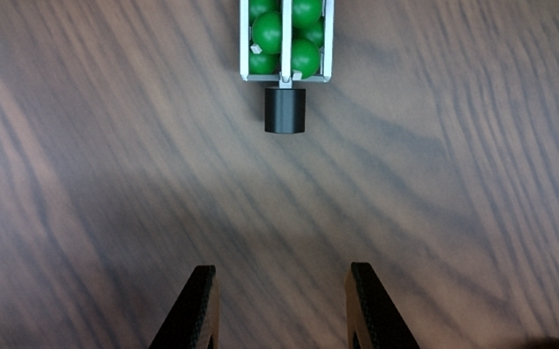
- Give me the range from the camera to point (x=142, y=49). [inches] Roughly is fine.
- 7 in.
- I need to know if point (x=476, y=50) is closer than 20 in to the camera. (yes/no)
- Yes.
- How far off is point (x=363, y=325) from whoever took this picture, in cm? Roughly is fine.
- 11 cm.
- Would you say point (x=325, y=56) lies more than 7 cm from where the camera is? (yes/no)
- Yes.
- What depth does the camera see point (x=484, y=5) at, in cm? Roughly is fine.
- 17 cm.
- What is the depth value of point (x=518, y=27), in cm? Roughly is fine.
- 17 cm.
